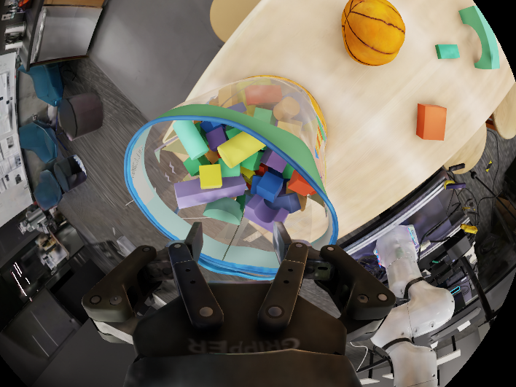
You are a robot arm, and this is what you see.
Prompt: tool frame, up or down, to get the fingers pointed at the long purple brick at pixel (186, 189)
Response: down

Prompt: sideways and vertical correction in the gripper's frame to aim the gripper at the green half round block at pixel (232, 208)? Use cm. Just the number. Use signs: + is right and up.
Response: (-0.9, -5.9)

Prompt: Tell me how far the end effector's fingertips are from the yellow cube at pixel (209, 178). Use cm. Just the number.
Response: 18.2

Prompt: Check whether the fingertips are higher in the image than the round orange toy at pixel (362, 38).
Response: no

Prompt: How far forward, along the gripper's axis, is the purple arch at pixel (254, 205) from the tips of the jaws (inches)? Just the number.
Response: 7.6

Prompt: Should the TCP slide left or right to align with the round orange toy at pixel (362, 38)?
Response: right

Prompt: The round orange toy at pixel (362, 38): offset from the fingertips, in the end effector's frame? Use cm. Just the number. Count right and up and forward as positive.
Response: (19.7, 24.4, 11.3)

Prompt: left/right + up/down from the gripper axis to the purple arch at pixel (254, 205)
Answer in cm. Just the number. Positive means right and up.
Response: (3.2, -4.8)

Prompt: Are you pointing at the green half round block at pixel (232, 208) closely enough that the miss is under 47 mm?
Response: no

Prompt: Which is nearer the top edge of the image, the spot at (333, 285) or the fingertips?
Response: the fingertips

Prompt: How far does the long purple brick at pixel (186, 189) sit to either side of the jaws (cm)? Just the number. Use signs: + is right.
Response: -9.0

